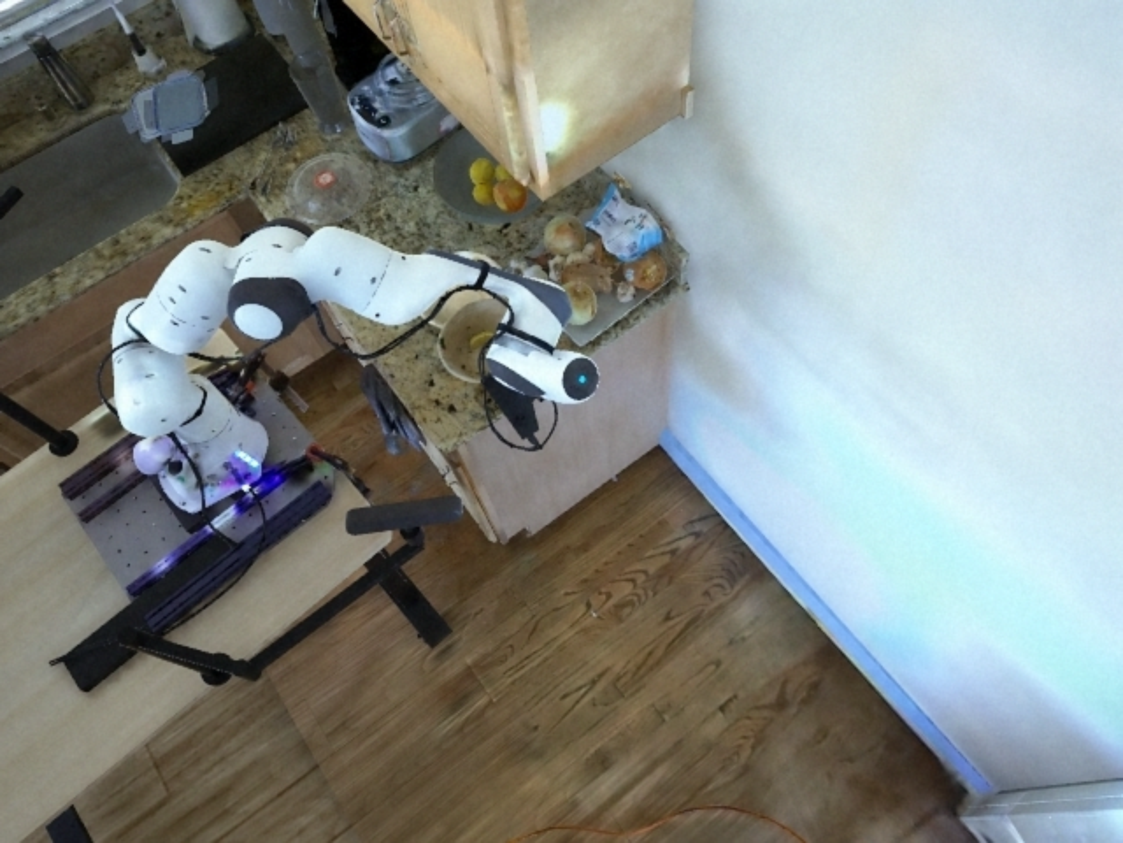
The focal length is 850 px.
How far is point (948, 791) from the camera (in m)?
2.229
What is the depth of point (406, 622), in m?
2.538
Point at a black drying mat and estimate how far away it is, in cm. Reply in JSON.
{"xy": [255, 108], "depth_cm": 220.8}
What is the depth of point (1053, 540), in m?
1.325
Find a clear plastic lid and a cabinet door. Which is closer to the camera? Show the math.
Clear plastic lid: pixel (334, 192), depth ≈ 203.5 cm
Cabinet door: pixel (441, 46), depth ≈ 134.6 cm
Compare the depths: 134.6 < 203.5
Closer to the camera: cabinet door
